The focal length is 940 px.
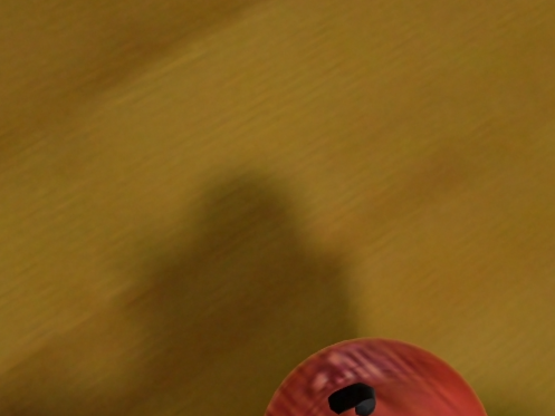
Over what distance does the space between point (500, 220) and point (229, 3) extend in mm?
93

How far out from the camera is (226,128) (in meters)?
0.237

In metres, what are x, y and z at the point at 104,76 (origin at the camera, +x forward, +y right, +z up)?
(0.244, -0.045, 0.034)

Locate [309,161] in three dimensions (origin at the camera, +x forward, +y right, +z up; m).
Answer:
(0.233, 0.008, 0.012)

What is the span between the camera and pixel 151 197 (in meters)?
0.230

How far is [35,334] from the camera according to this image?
0.708ft

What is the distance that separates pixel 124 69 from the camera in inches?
9.65

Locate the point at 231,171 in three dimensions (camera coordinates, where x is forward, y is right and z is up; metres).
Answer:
(0.232, -0.011, 0.009)

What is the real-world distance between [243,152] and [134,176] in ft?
0.091

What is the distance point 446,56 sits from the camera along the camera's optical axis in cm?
24.5

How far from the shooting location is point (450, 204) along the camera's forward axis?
0.745ft

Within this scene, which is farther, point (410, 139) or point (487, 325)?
point (410, 139)

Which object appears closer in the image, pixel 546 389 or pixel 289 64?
pixel 546 389

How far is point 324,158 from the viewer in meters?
0.233

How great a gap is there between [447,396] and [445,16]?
0.171m

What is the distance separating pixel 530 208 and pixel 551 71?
40 mm

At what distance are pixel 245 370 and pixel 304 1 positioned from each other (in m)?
0.102

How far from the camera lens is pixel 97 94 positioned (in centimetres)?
24.2

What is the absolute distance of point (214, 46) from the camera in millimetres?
247

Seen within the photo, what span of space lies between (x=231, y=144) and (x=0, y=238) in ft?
0.198
